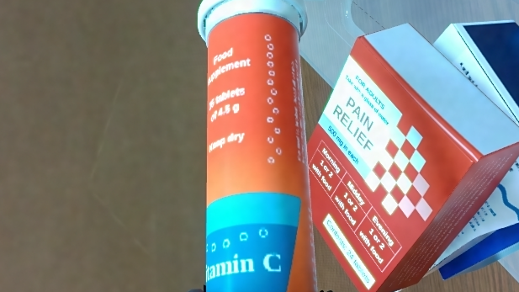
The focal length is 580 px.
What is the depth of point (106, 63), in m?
0.521
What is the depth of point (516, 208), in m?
0.208
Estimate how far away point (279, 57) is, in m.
0.162
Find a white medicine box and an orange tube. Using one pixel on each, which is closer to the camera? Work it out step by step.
White medicine box: at (507, 84), depth: about 21.3 cm
Orange tube: at (250, 206), depth: about 14.2 cm
Compare the depths: 14.2 < 21.3
Closer to the camera: orange tube
